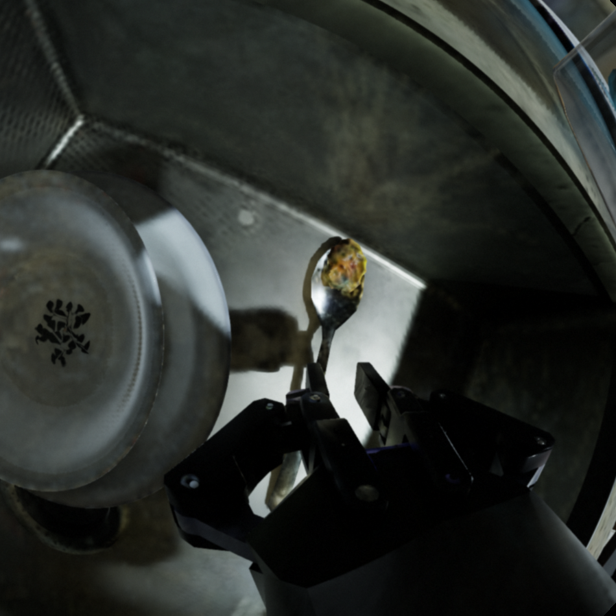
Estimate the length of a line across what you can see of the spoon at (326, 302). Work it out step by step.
Real span ≈ 3.0 cm
Edges: (311, 296), (353, 313)
Span in the image = √((353 − 311)² + (313 − 296)²) = 45 px
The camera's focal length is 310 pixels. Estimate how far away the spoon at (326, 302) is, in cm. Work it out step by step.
Distance from the camera = focal length × real span ÷ span in the image = 310 × 3.0 ÷ 45 = 20.7 cm
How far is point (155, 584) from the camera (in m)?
0.157
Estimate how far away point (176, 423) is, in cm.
14.1
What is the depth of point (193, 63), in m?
0.110
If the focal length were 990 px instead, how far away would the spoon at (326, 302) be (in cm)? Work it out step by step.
Distance from the camera = focal length × real span ÷ span in the image = 990 × 3.0 ÷ 45 = 66.0 cm
